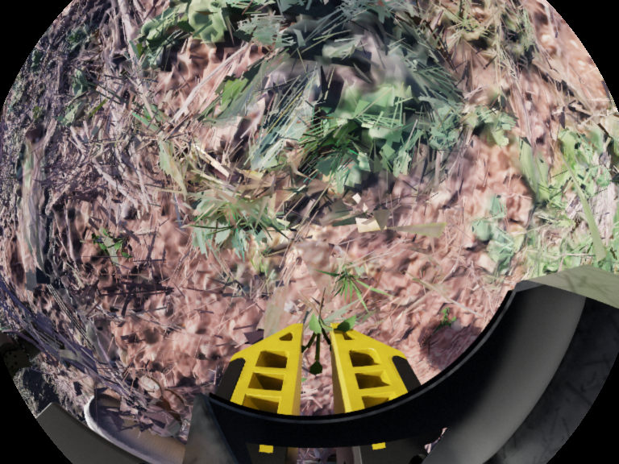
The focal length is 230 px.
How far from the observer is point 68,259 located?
17.4 cm

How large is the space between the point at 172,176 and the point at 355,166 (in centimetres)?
13.1

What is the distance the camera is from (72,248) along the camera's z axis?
0.562 feet

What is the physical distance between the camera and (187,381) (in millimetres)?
202

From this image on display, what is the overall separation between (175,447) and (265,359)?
486mm

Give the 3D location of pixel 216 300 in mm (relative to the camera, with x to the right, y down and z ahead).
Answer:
(-95, 70, 213)

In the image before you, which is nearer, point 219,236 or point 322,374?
point 219,236

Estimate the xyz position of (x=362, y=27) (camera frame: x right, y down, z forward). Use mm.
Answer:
(36, -140, 110)

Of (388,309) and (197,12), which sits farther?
(388,309)

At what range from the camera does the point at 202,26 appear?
115 mm

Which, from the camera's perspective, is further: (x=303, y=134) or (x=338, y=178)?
(x=338, y=178)

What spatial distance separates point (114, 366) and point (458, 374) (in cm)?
36.2

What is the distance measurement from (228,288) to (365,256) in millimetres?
134

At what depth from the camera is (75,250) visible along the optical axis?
0.174 m

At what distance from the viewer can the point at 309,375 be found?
22.9 centimetres

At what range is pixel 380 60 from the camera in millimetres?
114

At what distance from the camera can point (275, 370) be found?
0.069m
